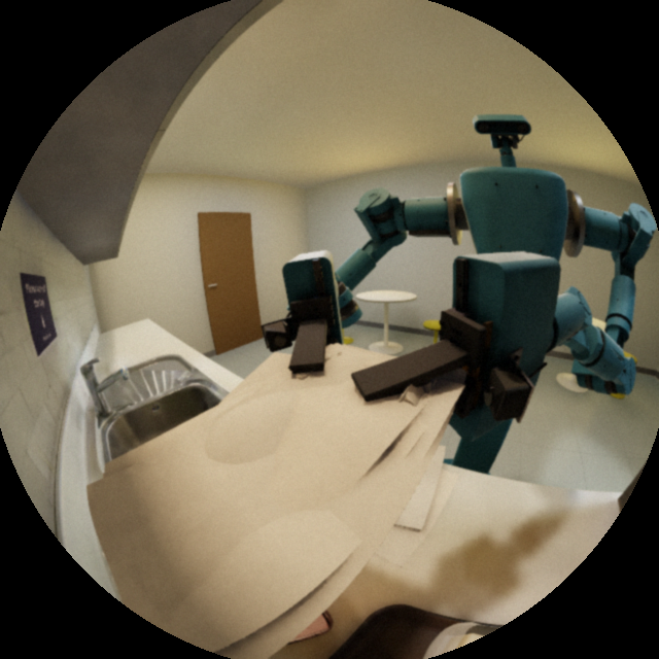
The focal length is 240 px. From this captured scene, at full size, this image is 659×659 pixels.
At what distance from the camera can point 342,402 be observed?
12.4 cm

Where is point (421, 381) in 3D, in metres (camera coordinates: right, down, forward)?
(0.052, 0.029, 0.124)

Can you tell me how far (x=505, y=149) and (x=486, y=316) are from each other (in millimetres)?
624

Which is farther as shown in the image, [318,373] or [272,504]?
[318,373]

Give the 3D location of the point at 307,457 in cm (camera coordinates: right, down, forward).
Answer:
(-1.0, 5.6, 9.4)

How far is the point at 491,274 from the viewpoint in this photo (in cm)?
11.0

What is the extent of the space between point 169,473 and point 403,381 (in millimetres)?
135

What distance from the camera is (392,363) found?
13.8cm

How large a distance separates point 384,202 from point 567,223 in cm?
49.3

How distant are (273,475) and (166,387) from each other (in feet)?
2.891

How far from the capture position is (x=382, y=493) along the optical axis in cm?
7.3

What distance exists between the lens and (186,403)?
2.407ft

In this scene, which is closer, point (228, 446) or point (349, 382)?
point (228, 446)

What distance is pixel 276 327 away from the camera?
0.766ft

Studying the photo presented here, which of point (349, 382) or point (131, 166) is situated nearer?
point (349, 382)

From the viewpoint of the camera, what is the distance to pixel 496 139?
361 millimetres

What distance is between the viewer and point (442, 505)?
0.922 feet
